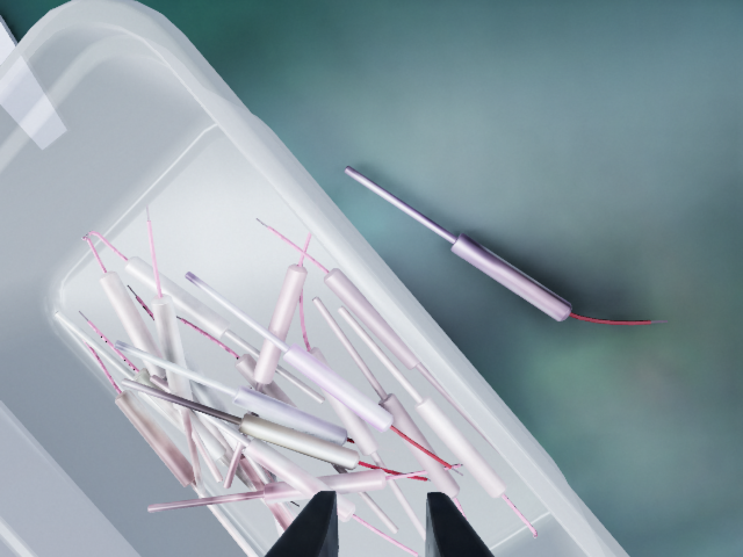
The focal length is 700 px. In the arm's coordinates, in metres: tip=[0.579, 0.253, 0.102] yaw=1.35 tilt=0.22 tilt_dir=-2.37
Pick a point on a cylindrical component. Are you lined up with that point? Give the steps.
Cylindrical component: pixel (514, 282)
Where the gripper would land: (444, 331)
Gap right in the image ≈ 0.019 m
Gap up in the image ≈ 0.017 m
Image right, in the arm's axes = (cos(yaw), sin(yaw)) = (cos(1.35), sin(1.35)) = (0.219, 0.976)
Image up, in the arm's axes = (-sin(yaw), cos(yaw)) = (-0.976, 0.219)
Move = gap right * image right + gap up * image up = 0.019 * (0.219, 0.976) + 0.017 * (-0.976, 0.219) = (-0.012, 0.022) m
New position = tip + move = (0.579, 0.253) + (-0.012, 0.022) = (0.567, 0.275) m
Distance to move = sqrt((-0.012)^2 + 0.022^2) = 0.025 m
Lined up (within 0.02 m)? 0.025 >= 0.02, so no
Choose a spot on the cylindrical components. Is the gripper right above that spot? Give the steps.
Cylindrical components: pixel (228, 439)
Where the gripper would land: (444, 331)
Gap right in the image ≈ -0.065 m
Gap up in the image ≈ -0.036 m
Image right, in the arm's axes = (cos(yaw), sin(yaw)) = (cos(1.35), sin(1.35)) = (0.219, 0.976)
Image up, in the arm's axes = (-sin(yaw), cos(yaw)) = (-0.976, 0.219)
Move = gap right * image right + gap up * image up = -0.065 * (0.219, 0.976) + (-0.036) * (-0.976, 0.219) = (0.021, -0.071) m
New position = tip + move = (0.579, 0.253) + (0.021, -0.071) = (0.600, 0.182) m
Distance to move = sqrt(0.021^2 + (-0.071)^2) = 0.074 m
Lined up (within 0.02 m)? 0.074 >= 0.02, so no
